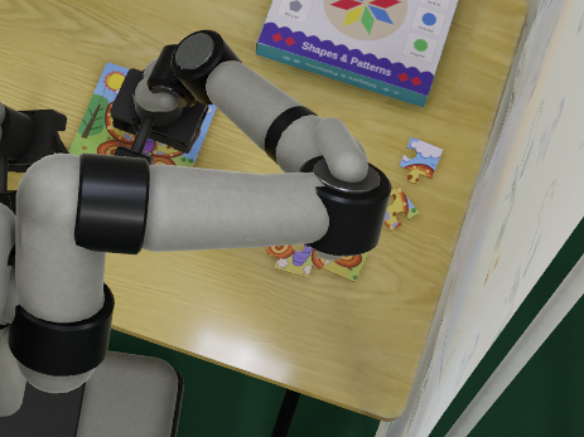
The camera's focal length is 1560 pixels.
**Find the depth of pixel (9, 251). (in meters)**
1.44 m

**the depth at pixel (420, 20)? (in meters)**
1.97 m

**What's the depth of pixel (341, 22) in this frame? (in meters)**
1.96 m

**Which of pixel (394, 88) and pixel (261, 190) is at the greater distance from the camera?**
pixel (394, 88)

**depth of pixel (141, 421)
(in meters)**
2.35 m

